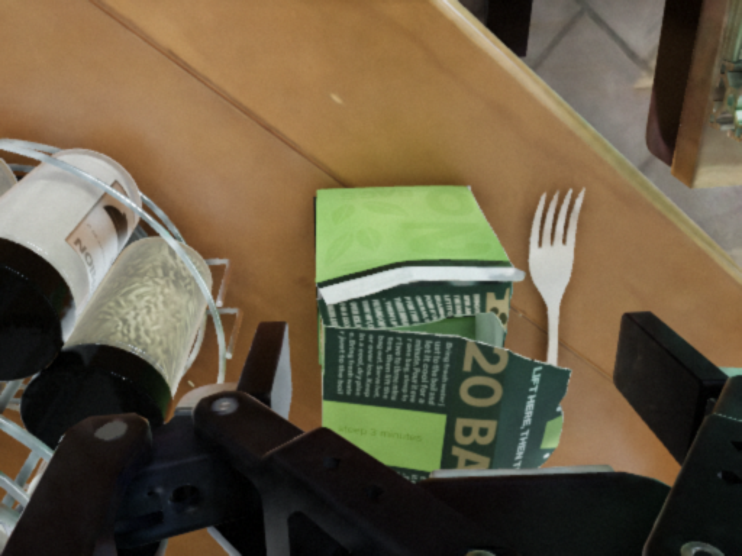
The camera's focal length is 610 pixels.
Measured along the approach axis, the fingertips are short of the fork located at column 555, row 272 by 0.12 m.
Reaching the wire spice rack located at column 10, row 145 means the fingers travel 0.14 m to the left, 0.04 m up and 0.06 m forward.
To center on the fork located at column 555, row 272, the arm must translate right.
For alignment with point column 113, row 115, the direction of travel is left.
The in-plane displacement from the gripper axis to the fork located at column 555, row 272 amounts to 0.07 m to the right and 0.03 m down.
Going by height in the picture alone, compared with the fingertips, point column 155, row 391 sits lower.
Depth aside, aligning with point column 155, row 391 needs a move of 0.09 m to the left and 0.03 m down.
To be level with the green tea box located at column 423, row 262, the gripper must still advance 0.03 m.
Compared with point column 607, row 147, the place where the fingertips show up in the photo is lower.
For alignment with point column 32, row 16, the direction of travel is left.
